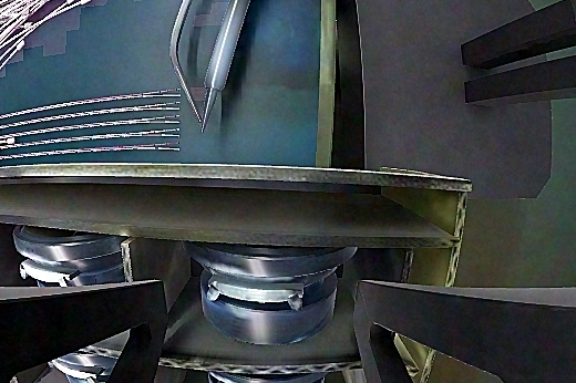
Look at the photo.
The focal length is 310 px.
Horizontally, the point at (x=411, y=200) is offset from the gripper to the right.
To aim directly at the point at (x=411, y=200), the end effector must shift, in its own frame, up.
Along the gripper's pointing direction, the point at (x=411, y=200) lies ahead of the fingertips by 2.2 cm.
